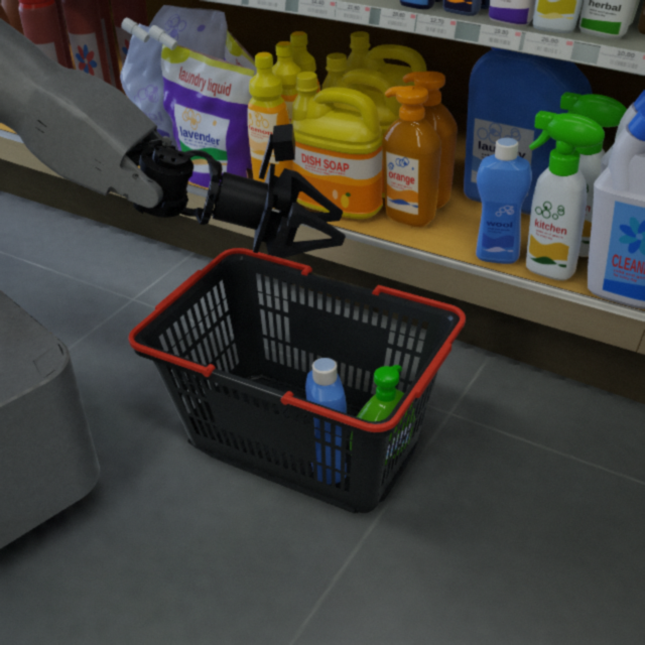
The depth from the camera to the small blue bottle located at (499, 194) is 117.8 cm.
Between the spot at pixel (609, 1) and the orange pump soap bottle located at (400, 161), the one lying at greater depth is the orange pump soap bottle located at (400, 161).
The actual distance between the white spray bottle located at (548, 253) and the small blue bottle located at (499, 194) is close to 10.6 cm.
